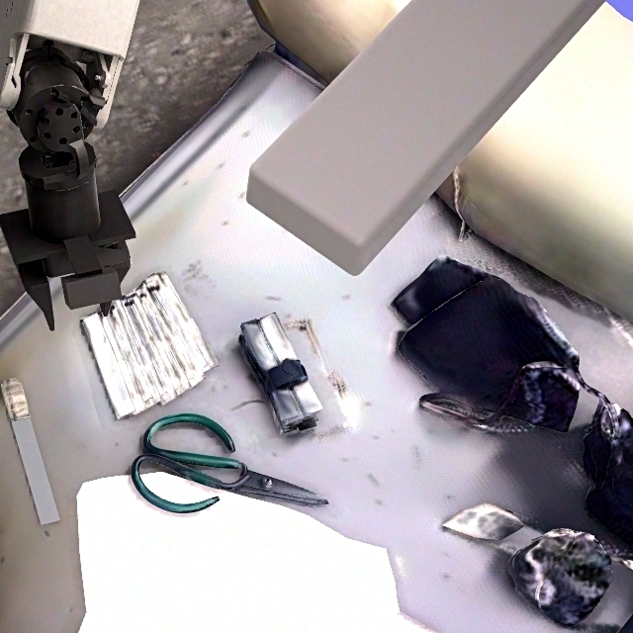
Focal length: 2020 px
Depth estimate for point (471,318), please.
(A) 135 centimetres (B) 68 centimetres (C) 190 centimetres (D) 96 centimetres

C

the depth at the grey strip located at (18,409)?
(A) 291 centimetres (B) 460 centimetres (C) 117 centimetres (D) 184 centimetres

D

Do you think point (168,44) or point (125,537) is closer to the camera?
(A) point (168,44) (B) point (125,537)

B

